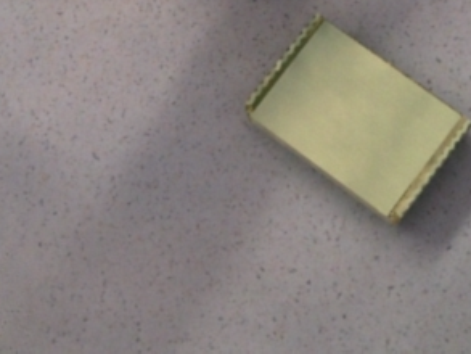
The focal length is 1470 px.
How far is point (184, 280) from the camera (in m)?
1.208
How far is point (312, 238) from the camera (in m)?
1.209
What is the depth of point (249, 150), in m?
1.235
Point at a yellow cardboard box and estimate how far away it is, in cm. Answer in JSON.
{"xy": [397, 127], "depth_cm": 118.8}
